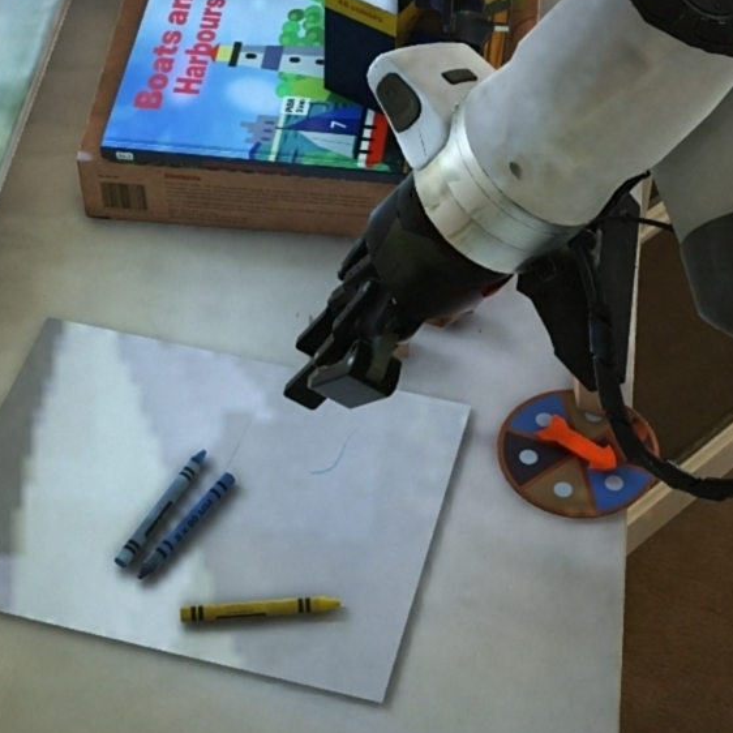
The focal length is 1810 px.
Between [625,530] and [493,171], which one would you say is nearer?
[493,171]

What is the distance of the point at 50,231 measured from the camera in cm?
122.0

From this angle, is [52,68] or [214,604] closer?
[214,604]

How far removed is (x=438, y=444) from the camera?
43.29 inches

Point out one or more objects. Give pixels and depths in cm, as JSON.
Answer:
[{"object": "picture book", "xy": [252, 93], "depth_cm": 121.7}, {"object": "light blue crayon", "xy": [180, 484], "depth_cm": 107.1}, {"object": "yellow crayon", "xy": [196, 616], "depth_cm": 101.3}, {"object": "round colourful disc", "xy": [582, 457], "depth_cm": 108.6}, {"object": "blue drawing stick", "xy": [172, 539], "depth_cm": 104.5}]

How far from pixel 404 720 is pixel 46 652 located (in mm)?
203

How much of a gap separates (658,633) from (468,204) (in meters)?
1.500

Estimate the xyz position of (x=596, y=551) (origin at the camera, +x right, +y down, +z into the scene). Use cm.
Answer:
(13.4, 10.7, 105.2)

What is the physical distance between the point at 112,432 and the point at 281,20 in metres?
0.339

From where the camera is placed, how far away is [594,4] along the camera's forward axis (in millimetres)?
811

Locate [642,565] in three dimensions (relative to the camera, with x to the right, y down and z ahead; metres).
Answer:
(0.358, 0.258, 2.355)

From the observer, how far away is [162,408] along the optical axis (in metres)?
1.117

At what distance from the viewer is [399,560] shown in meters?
1.045

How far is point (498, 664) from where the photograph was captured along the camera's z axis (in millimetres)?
1003

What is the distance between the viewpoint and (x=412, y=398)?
1123 millimetres

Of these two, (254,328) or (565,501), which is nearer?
(565,501)

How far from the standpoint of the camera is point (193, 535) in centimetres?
105.5

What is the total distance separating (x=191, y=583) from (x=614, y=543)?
0.247 m
